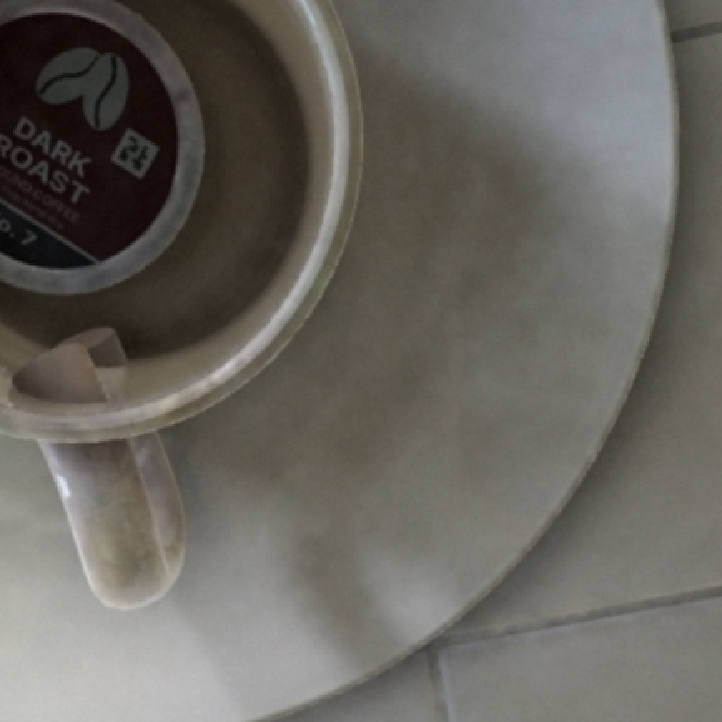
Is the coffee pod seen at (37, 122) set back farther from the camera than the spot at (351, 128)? yes
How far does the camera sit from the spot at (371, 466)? about 0.358 meters
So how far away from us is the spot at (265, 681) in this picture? about 0.345 meters
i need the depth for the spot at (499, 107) about 0.354 meters
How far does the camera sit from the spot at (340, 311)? about 0.361 meters
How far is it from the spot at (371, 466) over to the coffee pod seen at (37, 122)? about 0.100 meters
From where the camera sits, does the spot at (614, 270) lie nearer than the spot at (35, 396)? no
